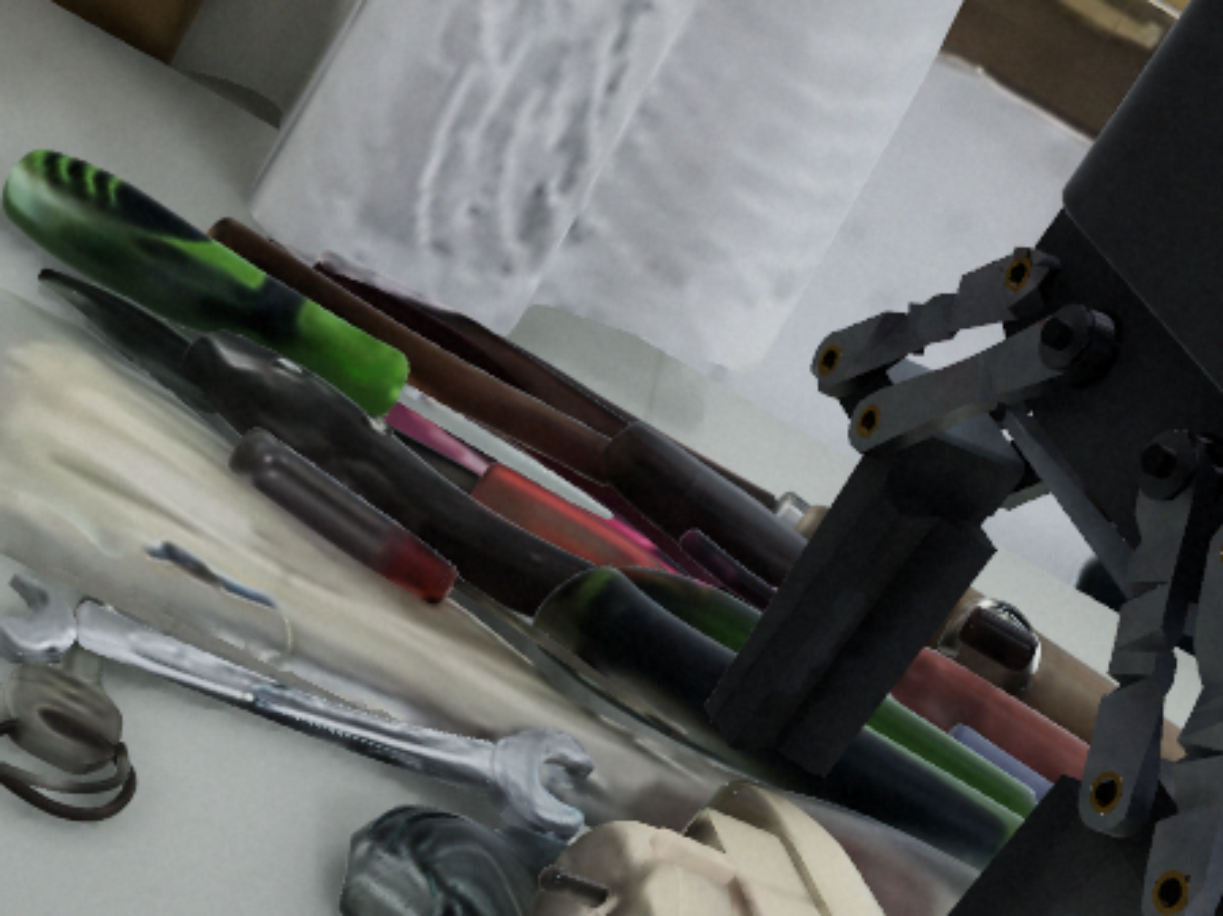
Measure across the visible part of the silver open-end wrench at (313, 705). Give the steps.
Real size ≈ 9.9 cm
Edge pixels: (29, 614), (543, 780)
Size in the image = sqrt((543 - 29)^2 + (780 - 614)^2) = 540 px
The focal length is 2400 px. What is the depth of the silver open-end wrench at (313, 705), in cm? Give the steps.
Depth = focal length * real size / size in the image = 2400 * 9.9 / 540 = 44.0 cm
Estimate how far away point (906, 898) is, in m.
0.454
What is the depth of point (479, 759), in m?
0.438
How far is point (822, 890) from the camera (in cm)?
39.4
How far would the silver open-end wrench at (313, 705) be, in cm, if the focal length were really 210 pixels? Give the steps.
Depth = focal length * real size / size in the image = 210 * 9.9 / 540 = 3.9 cm
